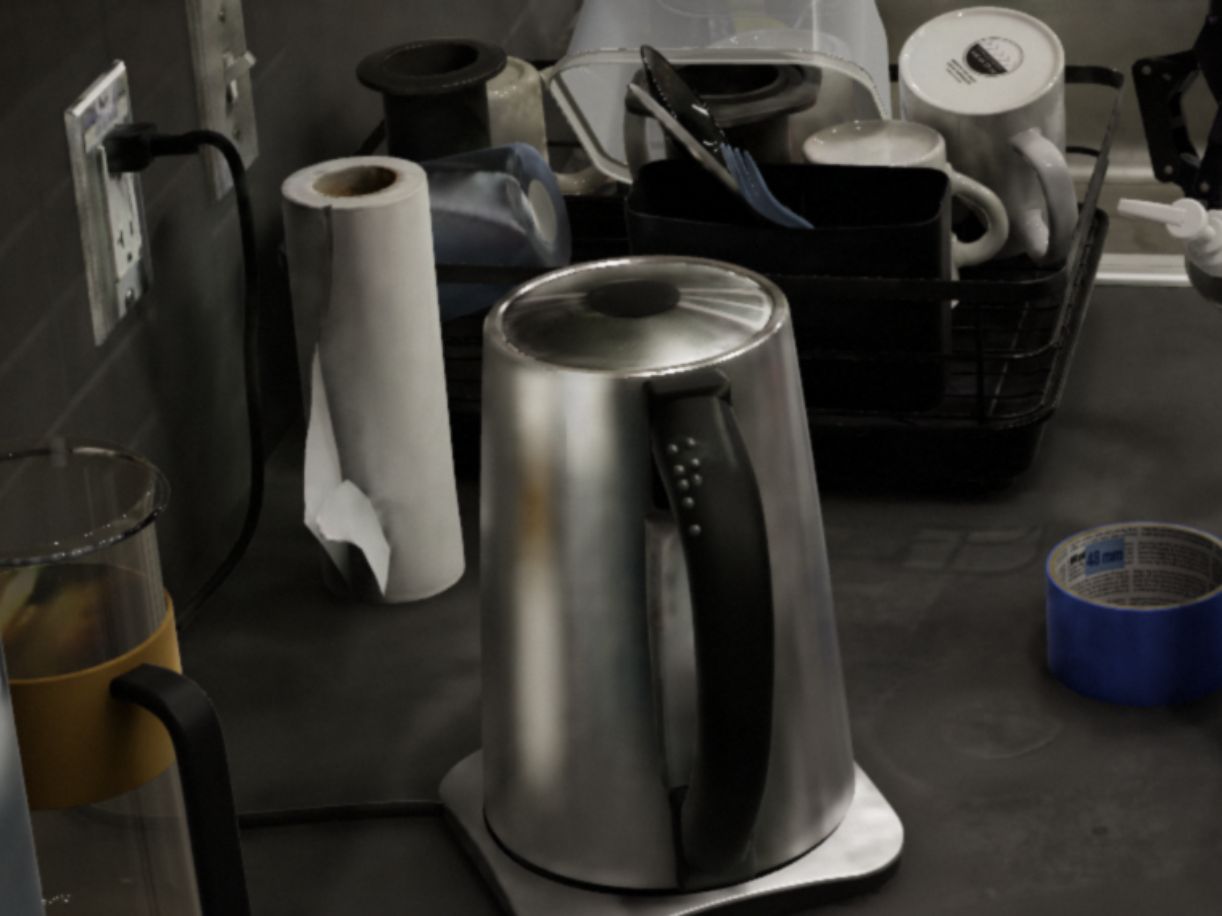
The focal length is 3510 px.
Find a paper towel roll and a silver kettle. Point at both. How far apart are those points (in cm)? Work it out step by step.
Paper towel roll: pixel (372, 393), depth ≈ 162.8 cm
Silver kettle: pixel (627, 556), depth ≈ 134.0 cm
Difference across the image ≈ 12.6 cm
Depth difference = 162.8 - 134.0 = 28.8 cm
Total distance = √(difference across the image² + depth difference²) = √(12.6² + 28.8²) = 31.4 cm
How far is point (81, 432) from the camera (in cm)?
157.9
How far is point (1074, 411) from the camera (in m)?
1.806
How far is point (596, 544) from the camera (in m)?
1.342
